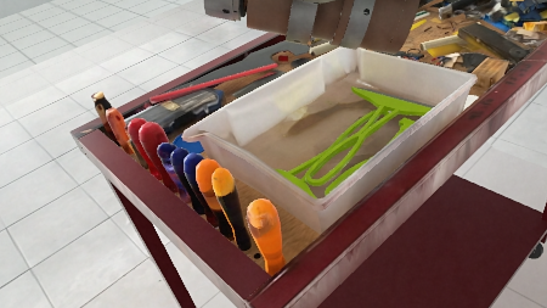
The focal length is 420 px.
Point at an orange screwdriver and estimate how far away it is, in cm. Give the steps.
Pixel: (266, 228)
Edges: (254, 240), (280, 233)
Apparent span = √((280 - 254)² + (240 - 233)²) = 27 px
True span ≈ 2.6 cm
Distance = focal length × true span / apparent span = 420 × 2.6 / 27 = 40.4 cm
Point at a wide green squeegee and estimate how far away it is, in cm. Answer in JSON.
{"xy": [411, 107], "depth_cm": 61.8}
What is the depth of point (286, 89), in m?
0.661
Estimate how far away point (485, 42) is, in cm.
72.3
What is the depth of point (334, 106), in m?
0.677
